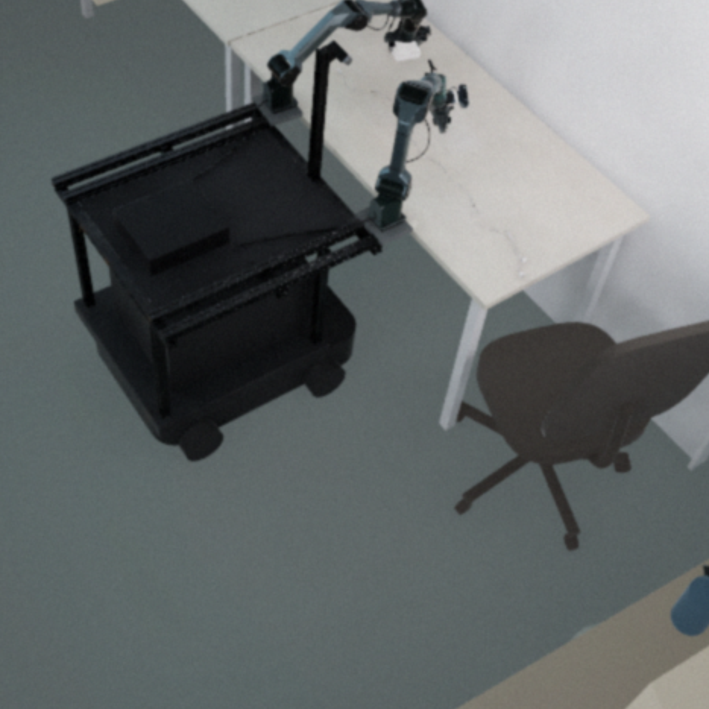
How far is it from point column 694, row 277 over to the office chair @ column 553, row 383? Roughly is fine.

Approximately 0.6 m.

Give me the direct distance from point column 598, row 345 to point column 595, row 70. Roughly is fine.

approx 0.9 m

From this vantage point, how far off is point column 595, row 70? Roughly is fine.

Estimated at 3.4 m.

